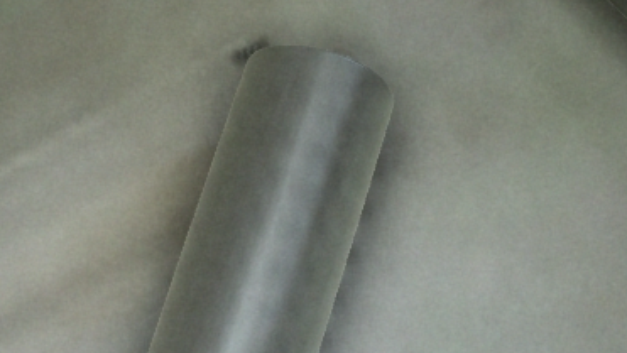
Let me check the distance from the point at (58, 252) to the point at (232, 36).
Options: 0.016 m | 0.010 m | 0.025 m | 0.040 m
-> 0.040 m
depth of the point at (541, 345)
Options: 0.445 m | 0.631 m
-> 0.631 m
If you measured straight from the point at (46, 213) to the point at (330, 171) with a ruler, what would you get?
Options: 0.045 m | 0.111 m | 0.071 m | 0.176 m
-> 0.045 m
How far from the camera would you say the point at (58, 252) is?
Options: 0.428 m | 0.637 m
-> 0.637 m
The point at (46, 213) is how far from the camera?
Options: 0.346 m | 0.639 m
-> 0.639 m
